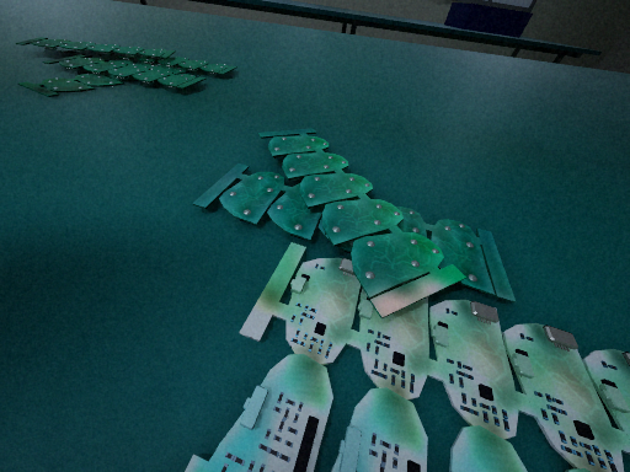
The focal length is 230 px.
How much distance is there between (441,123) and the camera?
0.199 m

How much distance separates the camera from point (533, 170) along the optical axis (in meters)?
0.153

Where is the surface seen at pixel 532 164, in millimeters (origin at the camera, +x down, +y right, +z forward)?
(-49, 149, 160)

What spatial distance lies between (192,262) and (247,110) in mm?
141

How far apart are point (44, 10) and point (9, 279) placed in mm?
604

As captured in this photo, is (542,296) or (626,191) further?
(626,191)

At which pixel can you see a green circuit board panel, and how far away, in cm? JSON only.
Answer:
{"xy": [370, 261], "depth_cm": 7.5}

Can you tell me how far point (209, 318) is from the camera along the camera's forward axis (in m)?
0.063

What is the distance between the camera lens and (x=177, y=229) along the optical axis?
8.4 cm

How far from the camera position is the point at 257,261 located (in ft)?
0.257

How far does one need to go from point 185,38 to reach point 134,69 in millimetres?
211

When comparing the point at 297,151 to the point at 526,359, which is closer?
the point at 526,359

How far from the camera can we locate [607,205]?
0.131 metres

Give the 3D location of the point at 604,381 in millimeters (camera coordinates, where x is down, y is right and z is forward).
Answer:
(38, 75, 60)

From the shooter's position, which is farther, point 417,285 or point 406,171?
point 406,171

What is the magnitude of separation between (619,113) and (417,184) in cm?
41.1

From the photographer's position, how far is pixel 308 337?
61 millimetres

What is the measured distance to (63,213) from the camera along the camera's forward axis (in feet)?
0.275
